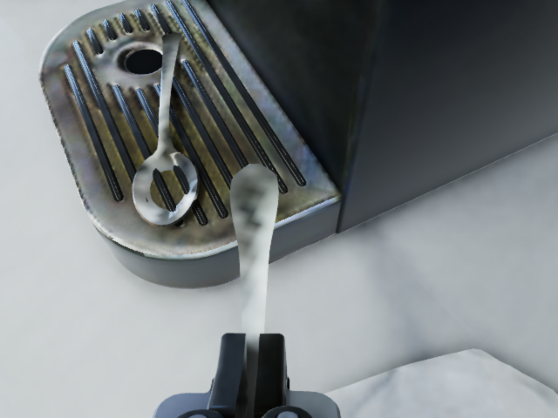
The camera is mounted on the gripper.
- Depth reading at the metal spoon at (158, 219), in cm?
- 23.1cm.
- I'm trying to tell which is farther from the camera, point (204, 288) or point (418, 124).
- Point (204, 288).
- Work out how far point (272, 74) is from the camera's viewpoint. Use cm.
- 26.6cm.
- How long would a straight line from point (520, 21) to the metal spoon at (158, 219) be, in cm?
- 17.7cm.
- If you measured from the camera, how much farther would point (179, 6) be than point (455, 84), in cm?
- 11.2cm.
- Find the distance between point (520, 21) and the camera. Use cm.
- 19.5cm.
